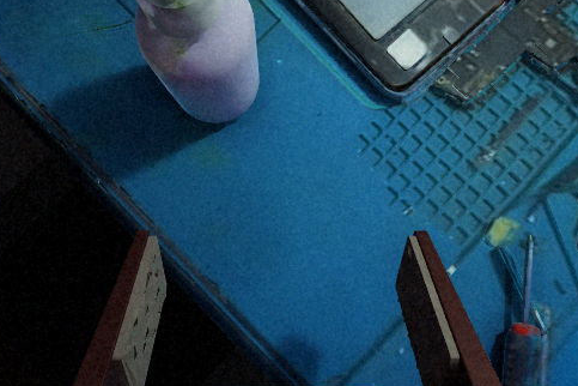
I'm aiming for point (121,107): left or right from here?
Left
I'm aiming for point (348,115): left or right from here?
Right
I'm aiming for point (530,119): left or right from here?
Right
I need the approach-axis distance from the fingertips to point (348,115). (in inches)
3 inches
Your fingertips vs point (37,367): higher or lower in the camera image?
Higher
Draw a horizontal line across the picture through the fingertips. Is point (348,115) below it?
No
